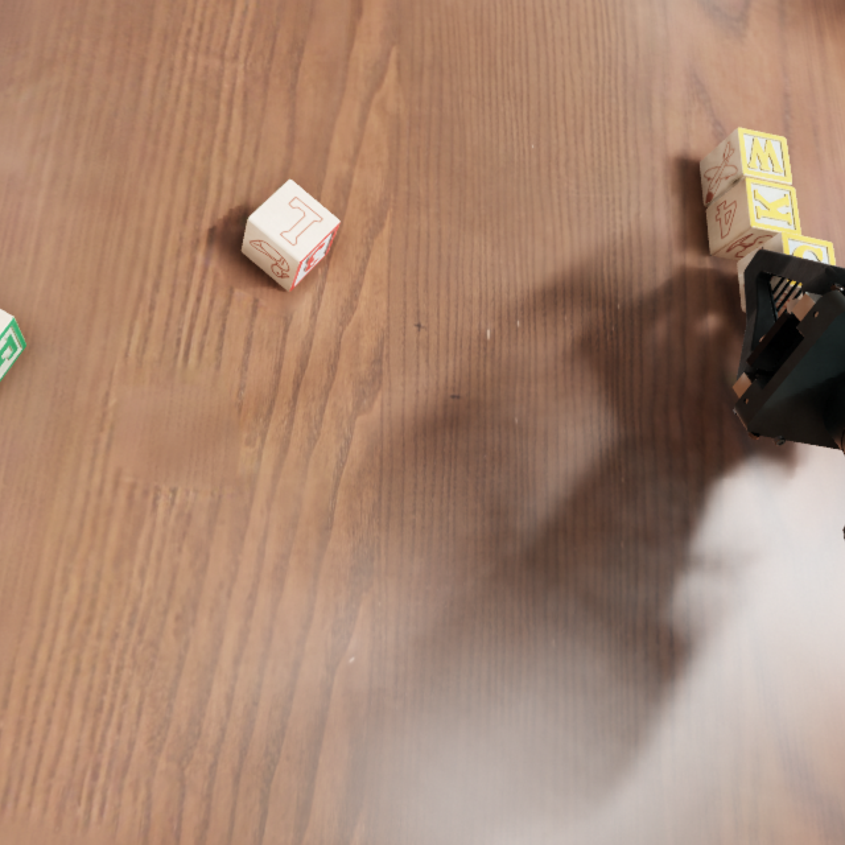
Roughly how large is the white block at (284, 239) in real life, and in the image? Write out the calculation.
Real span ≈ 4.0 cm
Endpoints: (260, 268), (316, 201)
Span in the image = √((316 − 260)² + (268 − 201)²) = 87 px
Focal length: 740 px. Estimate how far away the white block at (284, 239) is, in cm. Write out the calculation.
Distance = focal length × real span / span in the image = 740 × 4.0 / 87 = 34.0 cm
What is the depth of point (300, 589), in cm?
30.9
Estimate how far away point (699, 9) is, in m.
0.455
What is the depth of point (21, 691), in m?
0.278
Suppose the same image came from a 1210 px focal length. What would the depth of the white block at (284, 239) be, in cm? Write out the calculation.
Distance = focal length × real span / span in the image = 1210 × 4.0 / 87 = 55.6 cm
